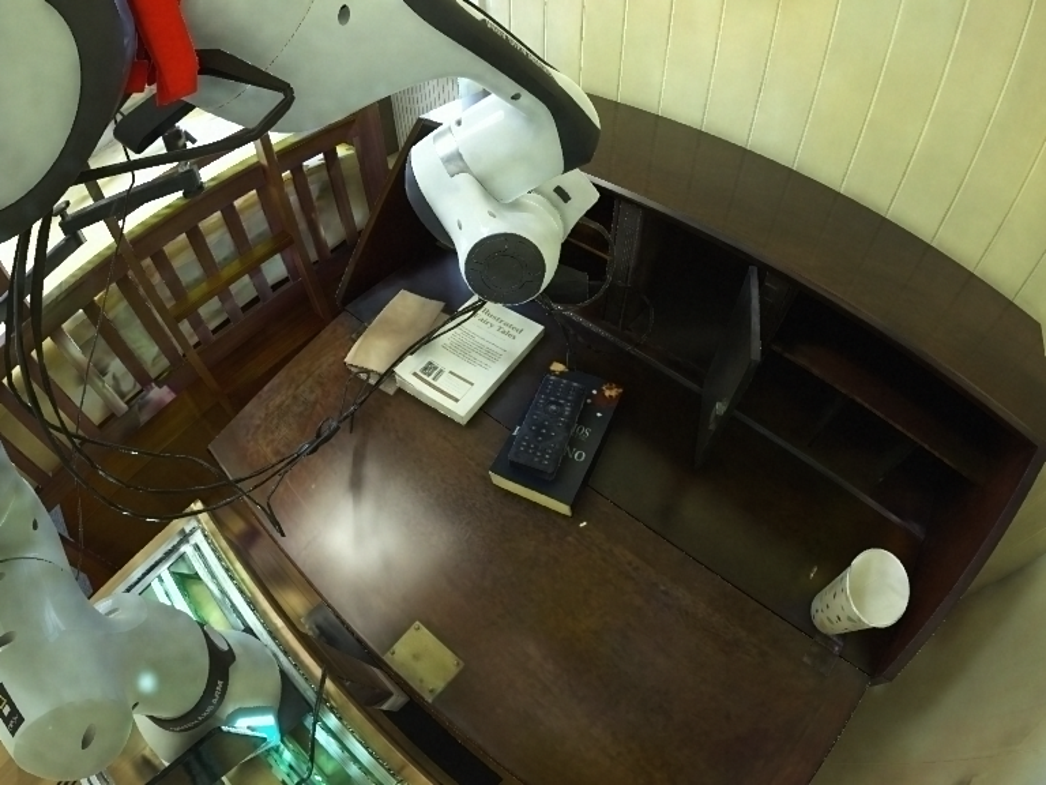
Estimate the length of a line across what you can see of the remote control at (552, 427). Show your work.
Physical size ≈ 5.9 cm
Opposite edges: (525, 417), (570, 435)
Size in pixels = √((570 - 525)² + (435 - 417)²) = 48 px
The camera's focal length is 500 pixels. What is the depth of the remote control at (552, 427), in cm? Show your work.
Distance from the camera = focal length × physical size / size in pixels = 500 × 5.9 / 48 = 61.5 cm
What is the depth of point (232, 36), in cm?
15.8
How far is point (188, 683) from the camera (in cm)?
32.8
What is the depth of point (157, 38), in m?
0.111
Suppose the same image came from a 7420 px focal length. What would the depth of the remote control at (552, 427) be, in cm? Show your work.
Distance from the camera = focal length × physical size / size in pixels = 7420 × 5.9 / 48 = 912.0 cm
